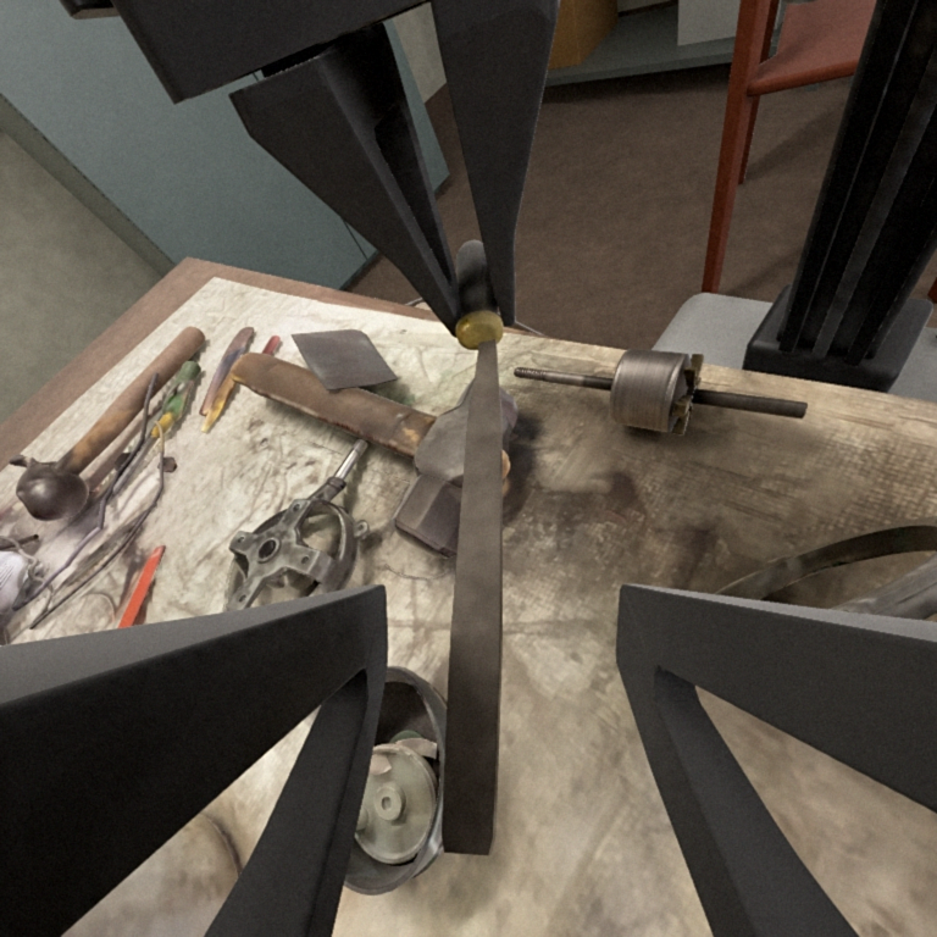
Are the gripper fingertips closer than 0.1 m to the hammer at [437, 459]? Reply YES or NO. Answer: NO
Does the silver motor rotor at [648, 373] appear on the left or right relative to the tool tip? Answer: Right
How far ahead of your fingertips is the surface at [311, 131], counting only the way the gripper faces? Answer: 2.4 cm
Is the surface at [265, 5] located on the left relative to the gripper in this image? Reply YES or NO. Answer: YES
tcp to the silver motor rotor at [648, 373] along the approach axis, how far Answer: 15.6 cm
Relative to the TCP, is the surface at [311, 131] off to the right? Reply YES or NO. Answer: NO
